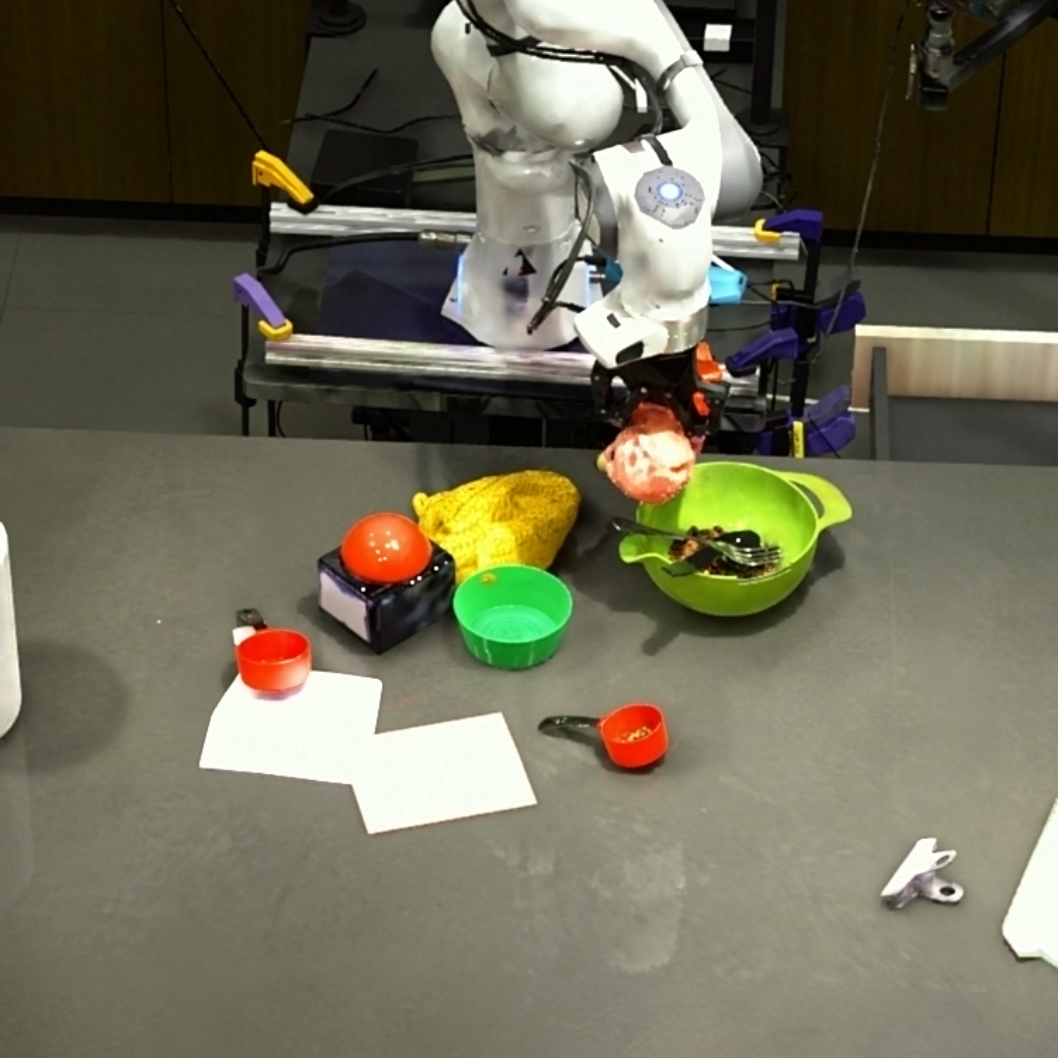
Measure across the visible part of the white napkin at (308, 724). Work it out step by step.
Actual size ~ 16.1 cm
Edges: (213, 714), (373, 732)
Size in the image = sqrt((373 - 213)**2 + (732 - 714)**2) = 161 px
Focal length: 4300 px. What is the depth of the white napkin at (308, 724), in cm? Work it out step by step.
Distance from the camera = focal length * actual size / size in the image = 4300 * 16.1 / 161 = 430.0 cm
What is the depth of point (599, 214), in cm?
415.7
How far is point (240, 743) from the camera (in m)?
4.244
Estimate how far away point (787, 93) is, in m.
6.234
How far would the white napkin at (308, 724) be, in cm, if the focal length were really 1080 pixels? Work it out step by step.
Distance from the camera = focal length * actual size / size in the image = 1080 * 16.1 / 161 = 108.0 cm
